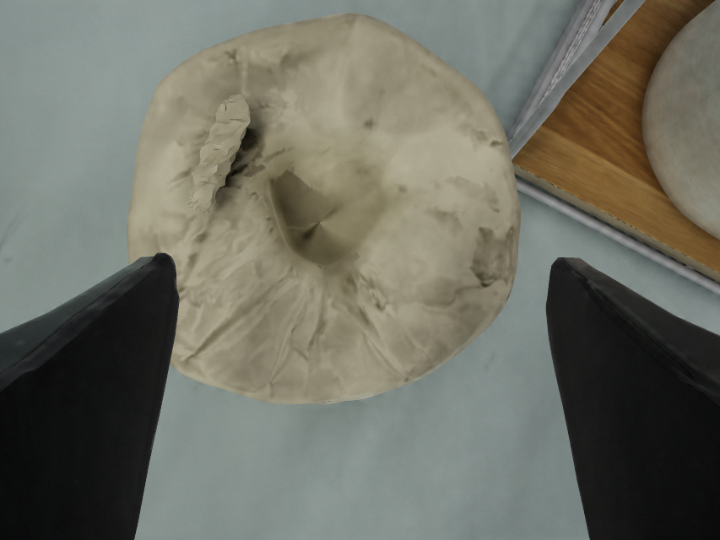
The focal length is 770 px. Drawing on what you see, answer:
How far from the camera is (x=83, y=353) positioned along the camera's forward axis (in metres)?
0.106

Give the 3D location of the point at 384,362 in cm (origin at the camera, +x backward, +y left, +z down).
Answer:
(-20.6, -0.7, 2.5)

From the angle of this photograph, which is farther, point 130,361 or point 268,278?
point 268,278

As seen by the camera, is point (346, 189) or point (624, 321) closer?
point (624, 321)

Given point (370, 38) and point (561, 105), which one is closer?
point (370, 38)

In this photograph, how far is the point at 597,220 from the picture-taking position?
32.7 cm

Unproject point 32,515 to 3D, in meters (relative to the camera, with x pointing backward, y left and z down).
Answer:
(-0.092, 0.039, 0.029)

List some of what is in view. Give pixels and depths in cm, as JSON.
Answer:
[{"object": "cream paper roll", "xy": [320, 216], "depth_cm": 23.8}, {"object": "white wire shelf", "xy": [531, 121], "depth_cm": 27.0}]

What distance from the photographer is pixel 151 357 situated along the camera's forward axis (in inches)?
5.43

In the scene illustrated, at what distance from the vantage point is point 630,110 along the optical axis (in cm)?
32.6

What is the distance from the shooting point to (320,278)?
0.211m

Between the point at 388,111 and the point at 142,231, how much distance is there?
0.246 feet

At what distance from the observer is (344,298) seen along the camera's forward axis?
0.687 feet

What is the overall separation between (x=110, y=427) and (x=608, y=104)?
0.269m

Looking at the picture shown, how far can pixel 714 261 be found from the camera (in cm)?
31.8

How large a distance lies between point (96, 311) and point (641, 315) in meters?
0.080

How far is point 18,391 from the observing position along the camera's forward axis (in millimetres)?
87

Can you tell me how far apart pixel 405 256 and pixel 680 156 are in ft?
0.498
